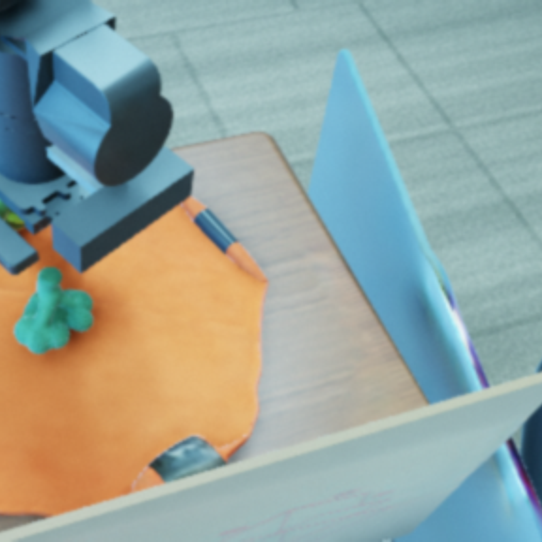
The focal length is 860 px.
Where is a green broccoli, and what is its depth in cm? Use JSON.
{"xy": [47, 328], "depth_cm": 59.3}
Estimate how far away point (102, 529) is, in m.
0.389
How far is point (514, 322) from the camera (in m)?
1.596
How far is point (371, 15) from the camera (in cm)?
217.2
